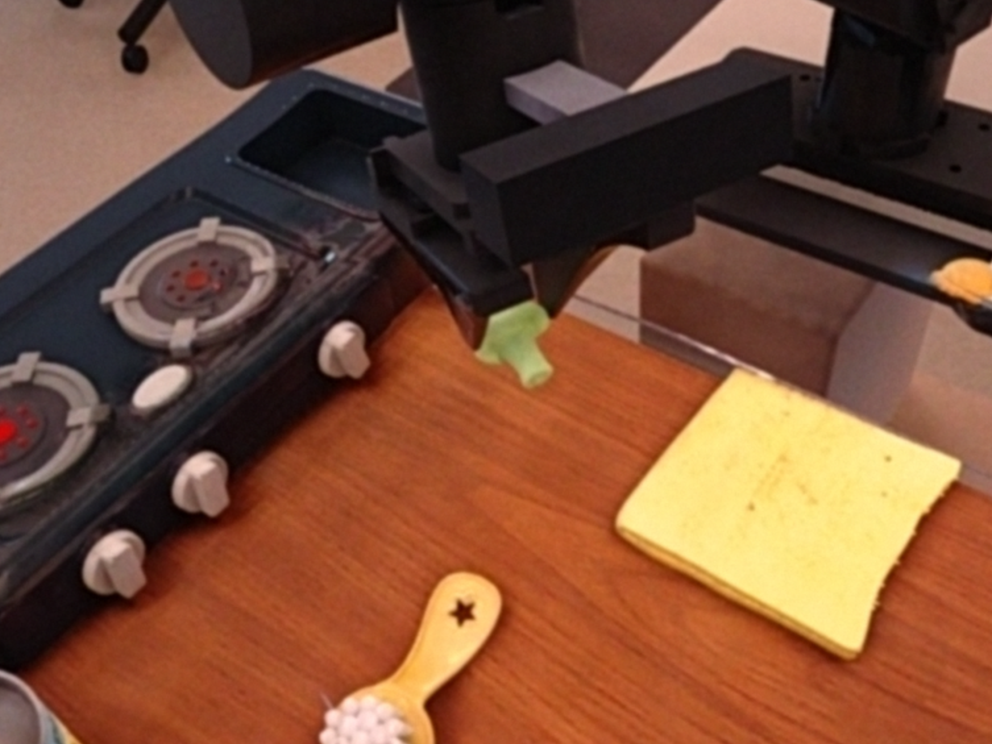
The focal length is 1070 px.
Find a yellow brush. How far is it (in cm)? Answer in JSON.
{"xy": [394, 719], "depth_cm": 36.3}
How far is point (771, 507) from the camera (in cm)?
43.1
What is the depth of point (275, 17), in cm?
27.9
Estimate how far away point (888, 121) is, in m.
0.534
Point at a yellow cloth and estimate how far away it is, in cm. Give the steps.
Location: (796, 516)
Endpoints: (675, 439), (897, 558)
Apparent span = √((897 − 675)² + (558 − 439)²) = 252 px
True span ≈ 10.1 cm
Distance from the camera = focal length × true span / apparent span = 1070 × 10.1 / 252 = 42.9 cm
